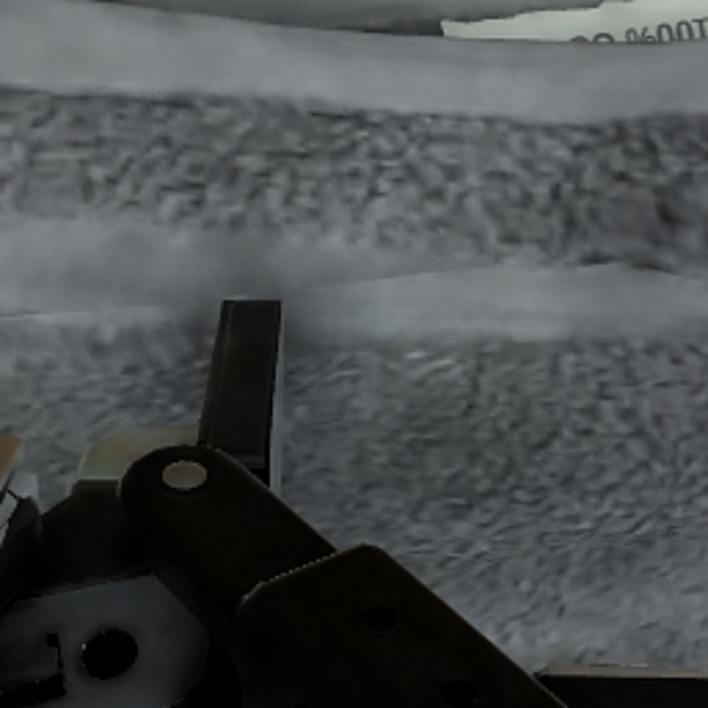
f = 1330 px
Question: Give me the range from the camera to the point at (373, 285). Answer in centimeters. Format: JSON
Answer: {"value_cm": 16.5}

Question: In terms of distance from the camera, by what margin does the point at (563, 634) exceed the point at (643, 334), in centimeters? Format: JSON
Answer: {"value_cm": 4.2}

Question: Could you check which is nearer to the camera, the point at (246, 552) or the point at (599, 640)? Format: JSON
Answer: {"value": "point at (246, 552)"}

Question: Let me know the depth of the point at (133, 34). Answer in centimeters. Format: JSON
Answer: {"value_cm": 16.5}

Question: How far away from the viewer does the point at (61, 42) sit, in centimeters? Format: JSON
Answer: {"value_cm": 16.3}

